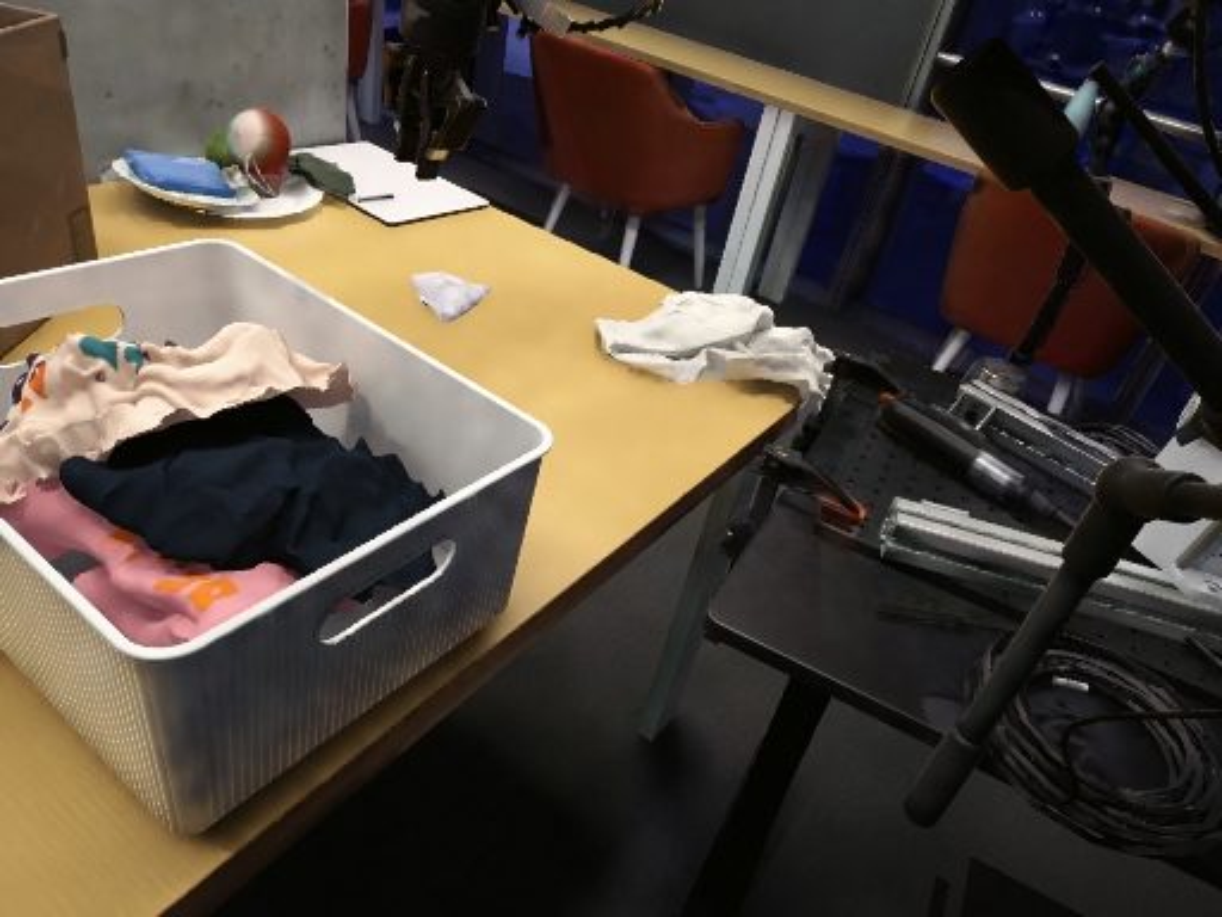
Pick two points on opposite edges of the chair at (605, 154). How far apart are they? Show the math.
Real size: about 63.3 cm
Edges: (539, 135), (725, 189)
Size in the image = sqrt((725 - 539)^2 + (189 - 135)^2) = 194 px
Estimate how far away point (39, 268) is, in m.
0.846
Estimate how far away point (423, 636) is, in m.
0.582
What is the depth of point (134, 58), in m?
1.136
